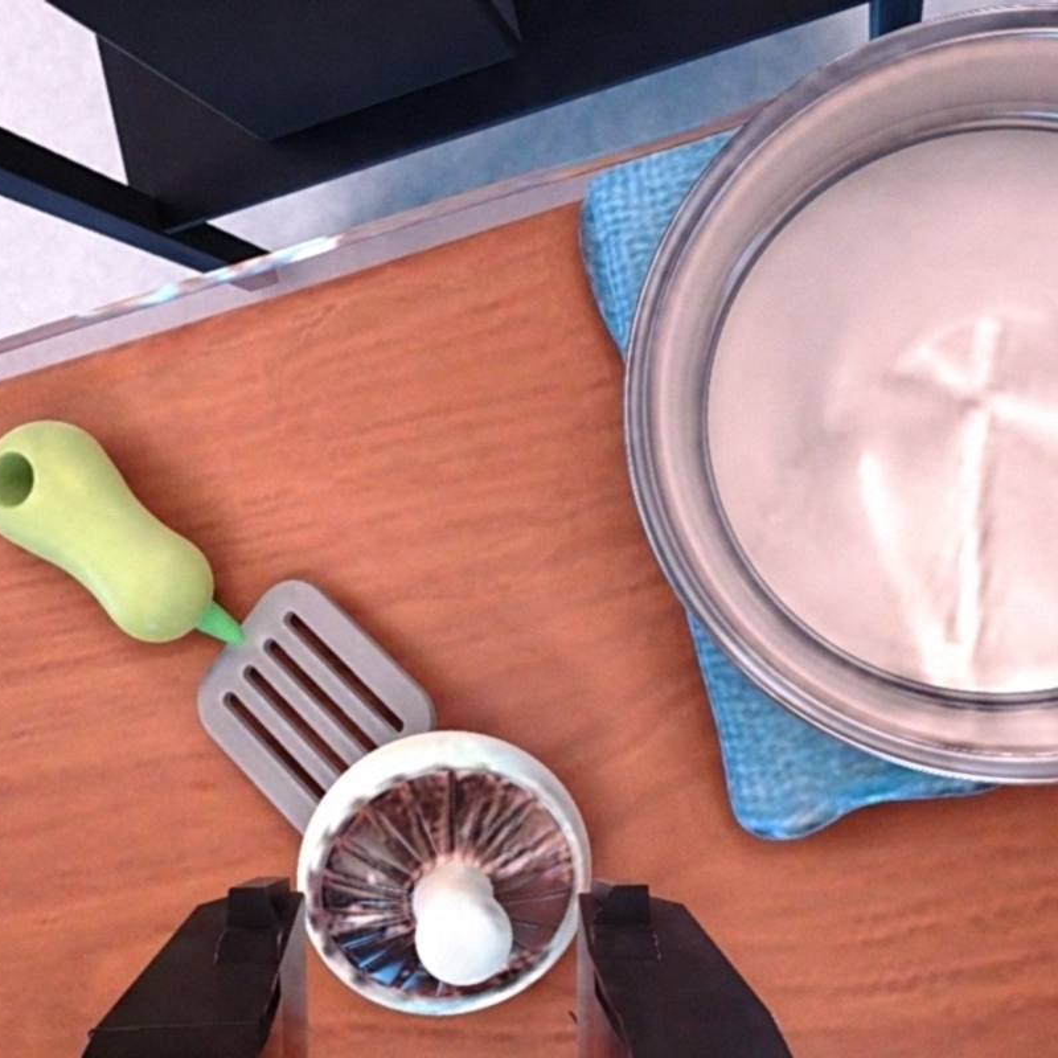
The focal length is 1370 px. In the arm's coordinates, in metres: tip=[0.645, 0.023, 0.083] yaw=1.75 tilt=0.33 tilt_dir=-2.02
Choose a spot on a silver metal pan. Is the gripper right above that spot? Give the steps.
Silver metal pan: at (1028, 454)
Spot straight below the gripper: (538, 878)
Error right in the image ~ 0.070 m
Error up in the image ~ 0.063 m
Image right, in the arm's axes = (cos(yaw), sin(yaw)) = (cos(1.75), sin(1.75)) = (-0.178, 0.984)
Image up, in the arm's axes = (-sin(yaw), cos(yaw)) = (-0.984, -0.178)
Move = error right * image right + error up * image up = 0.070 * (-0.178, 0.984) + 0.063 * (-0.984, -0.178) = (-0.074, 0.058) m
New position = tip + move = (0.645, 0.023) + (-0.074, 0.058) = (0.571, 0.081) m
Length of the move = sqrt((-0.074)**2 + 0.058**2) = 0.094 m
Lined up (within 0.02 m)? 0.094 >= 0.02, so no
